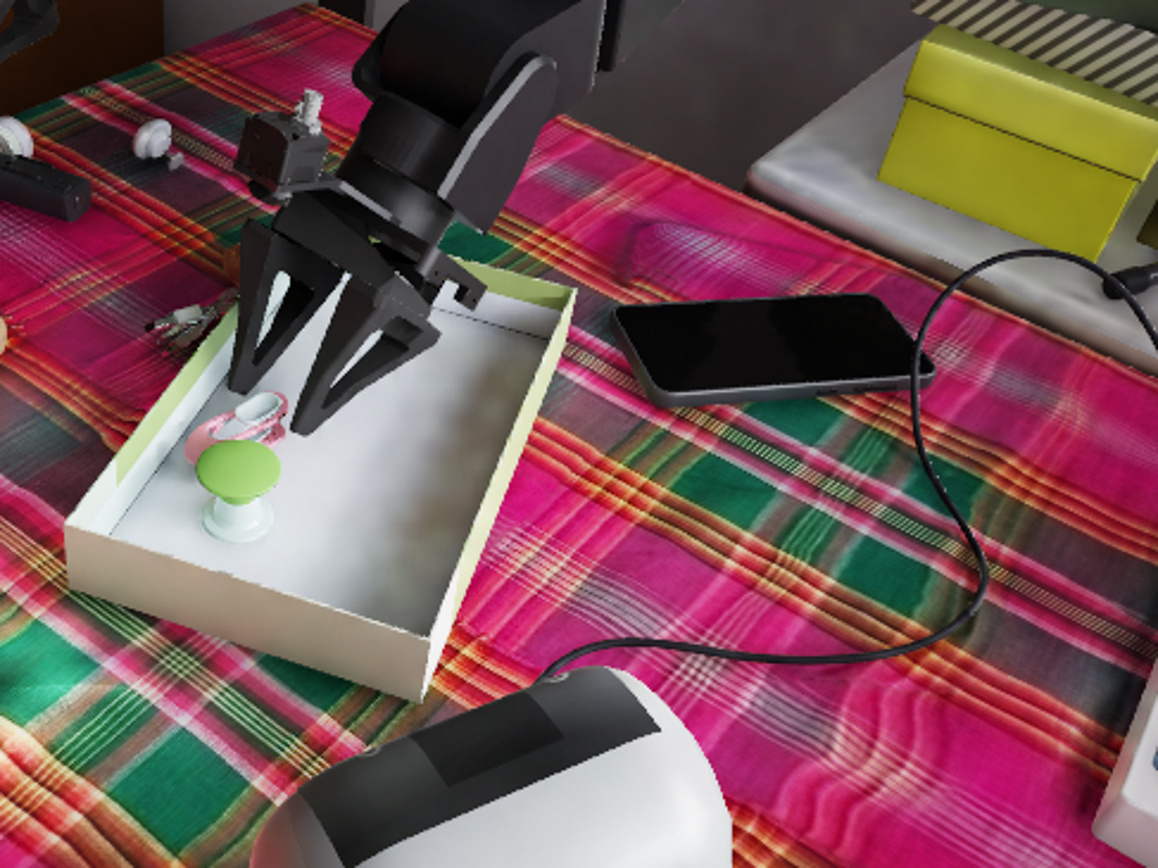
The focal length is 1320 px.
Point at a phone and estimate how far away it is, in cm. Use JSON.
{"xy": [788, 357], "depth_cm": 69.7}
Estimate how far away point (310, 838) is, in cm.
30.9
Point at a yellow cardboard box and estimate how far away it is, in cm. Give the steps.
Position in the image: (985, 181)
Edges: (889, 142), (1119, 221)
Apparent size = √((1119 - 889)² + (221 - 142)²) = 243 px
Actual size ≈ 14.6 cm
Depth = focal length · actual size / apparent size = 1320 · 14.6 / 243 = 79.3 cm
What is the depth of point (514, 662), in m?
0.53
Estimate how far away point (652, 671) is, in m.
0.54
